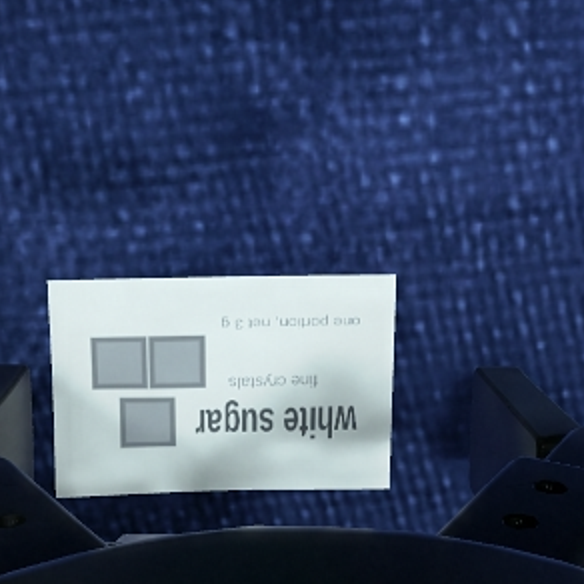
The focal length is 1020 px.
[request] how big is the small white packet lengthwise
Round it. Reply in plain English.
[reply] Tip to tip, the small white packet measures about 2 in.
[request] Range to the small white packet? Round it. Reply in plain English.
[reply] Seen from the camera, the small white packet lies at a depth of 7 in.
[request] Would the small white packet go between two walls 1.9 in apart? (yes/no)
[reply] yes
